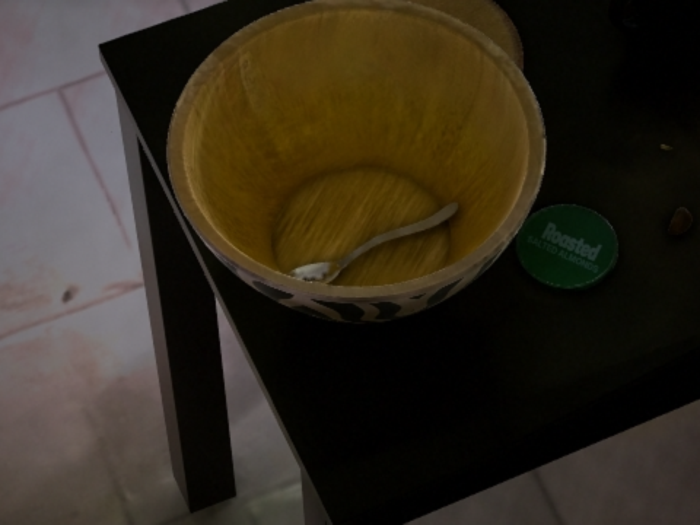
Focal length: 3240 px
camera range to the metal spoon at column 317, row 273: 2.75 m
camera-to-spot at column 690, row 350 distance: 2.73 m
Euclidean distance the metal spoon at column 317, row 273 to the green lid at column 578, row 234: 0.23 m
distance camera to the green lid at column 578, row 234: 2.79 m
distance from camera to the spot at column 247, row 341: 2.74 m
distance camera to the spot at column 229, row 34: 2.93 m
